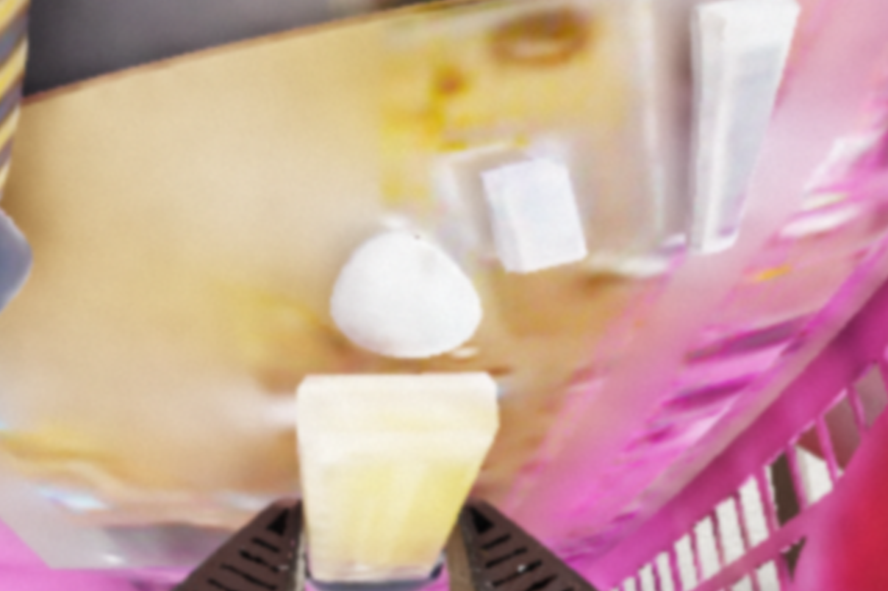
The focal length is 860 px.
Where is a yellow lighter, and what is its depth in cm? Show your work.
Location: (362, 484)
Edge pixels: (303, 489), (471, 486)
Size in the image = √((471 − 303)² + (489 − 486)²) = 168 px
Physical size ≈ 1.9 cm
Distance = focal length × physical size ÷ size in the image = 860 × 1.9 ÷ 168 = 9.7 cm
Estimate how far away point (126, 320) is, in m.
0.117
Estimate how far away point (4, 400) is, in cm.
14.0
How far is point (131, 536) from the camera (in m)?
0.198
